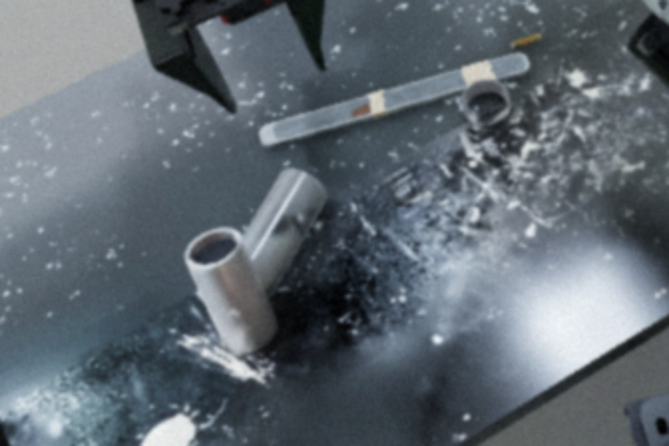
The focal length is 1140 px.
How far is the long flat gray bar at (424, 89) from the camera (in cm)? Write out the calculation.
Physical size ≈ 19.9 cm
Edge pixels: (260, 138), (527, 60)
Size in pixels = √((527 - 260)² + (138 - 60)²) = 278 px
Distance from the camera = focal length × physical size / size in pixels = 1140 × 19.9 / 278 = 81.6 cm
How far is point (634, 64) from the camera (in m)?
0.811
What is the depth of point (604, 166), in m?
0.758
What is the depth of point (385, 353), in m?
0.691
